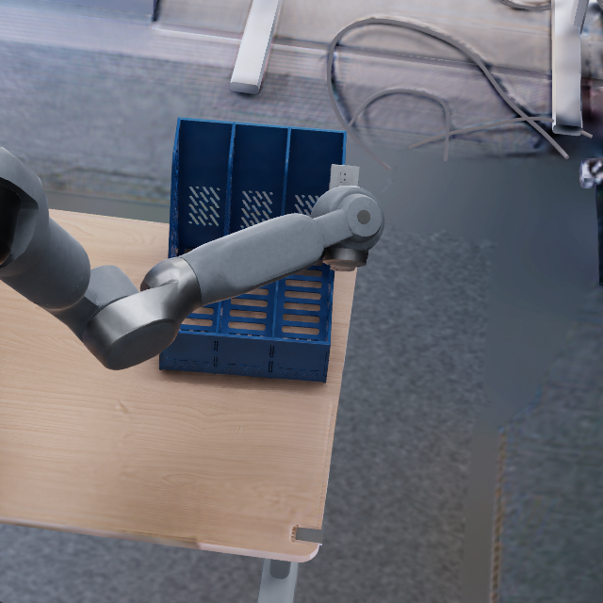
the spot at pixel 272,189 rearward offset from the spot at pixel 244,263: 0.48 m
depth to the spot at pixel 140,367: 2.51 m
the spot at pixel 199,449 depth (from camera): 2.41 m
est. distance the spot at pixel 108,476 to the spot at pixel 244,263: 0.45 m
